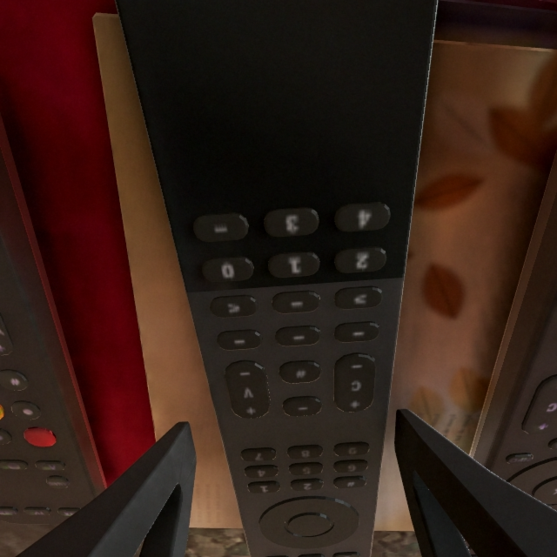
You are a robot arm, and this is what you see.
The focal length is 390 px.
[INFO] farther object (the point at (212, 249) | the point at (426, 260)): the point at (426, 260)
[INFO] the point at (32, 221) distance from the point at (379, 335): 3.4 inches
[INFO] the point at (98, 416) depth: 5.3 inches
